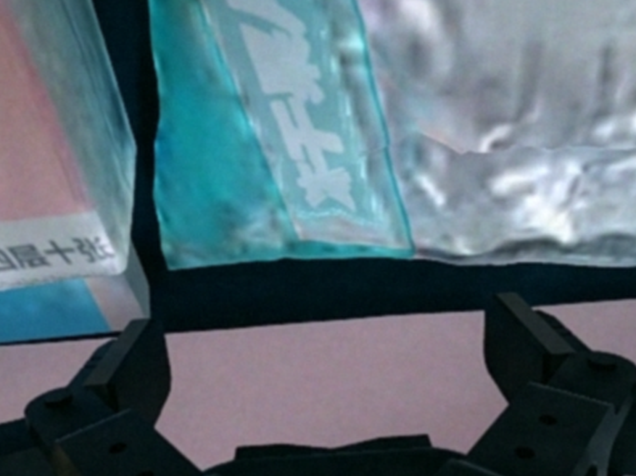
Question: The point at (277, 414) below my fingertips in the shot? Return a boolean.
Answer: True.

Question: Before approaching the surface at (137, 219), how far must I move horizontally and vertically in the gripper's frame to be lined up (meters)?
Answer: Left: 0.058 m and up: 0.025 m.

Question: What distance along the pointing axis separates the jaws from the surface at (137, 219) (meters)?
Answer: 0.029 m.

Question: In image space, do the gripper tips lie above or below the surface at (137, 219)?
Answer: Below.

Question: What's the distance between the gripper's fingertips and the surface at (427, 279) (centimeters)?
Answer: 5.5 cm.

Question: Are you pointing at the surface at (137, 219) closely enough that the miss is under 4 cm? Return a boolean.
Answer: False

